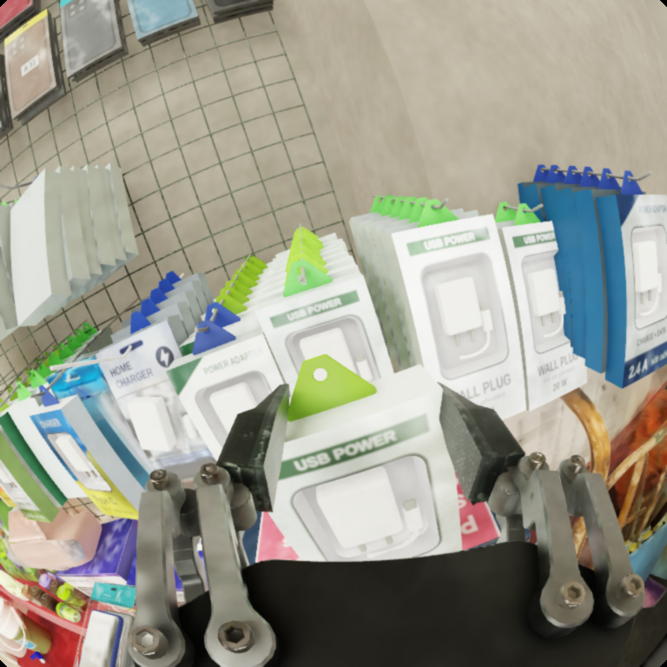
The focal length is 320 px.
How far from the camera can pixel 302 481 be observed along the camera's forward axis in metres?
0.129

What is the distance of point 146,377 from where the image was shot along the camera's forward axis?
0.288 metres

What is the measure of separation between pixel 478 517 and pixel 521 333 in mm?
204

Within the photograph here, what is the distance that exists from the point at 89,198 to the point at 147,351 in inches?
9.02

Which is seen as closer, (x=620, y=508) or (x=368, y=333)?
(x=368, y=333)

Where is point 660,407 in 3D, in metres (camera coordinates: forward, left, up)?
(0.624, -1.041, -0.236)

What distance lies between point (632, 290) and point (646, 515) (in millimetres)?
638

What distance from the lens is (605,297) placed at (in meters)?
0.227

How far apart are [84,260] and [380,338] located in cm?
32.4

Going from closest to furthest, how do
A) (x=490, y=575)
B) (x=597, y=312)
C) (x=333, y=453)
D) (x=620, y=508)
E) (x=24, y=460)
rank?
1. (x=490, y=575)
2. (x=333, y=453)
3. (x=597, y=312)
4. (x=24, y=460)
5. (x=620, y=508)

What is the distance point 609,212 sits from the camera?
194mm

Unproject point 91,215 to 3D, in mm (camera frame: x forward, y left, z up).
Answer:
(302, 300, 146)

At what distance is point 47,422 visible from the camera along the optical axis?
0.790ft

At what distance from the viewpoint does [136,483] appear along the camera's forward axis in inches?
11.51

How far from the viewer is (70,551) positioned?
31.9cm

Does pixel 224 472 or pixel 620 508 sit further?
pixel 620 508

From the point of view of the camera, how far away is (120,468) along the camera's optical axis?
10.93 inches
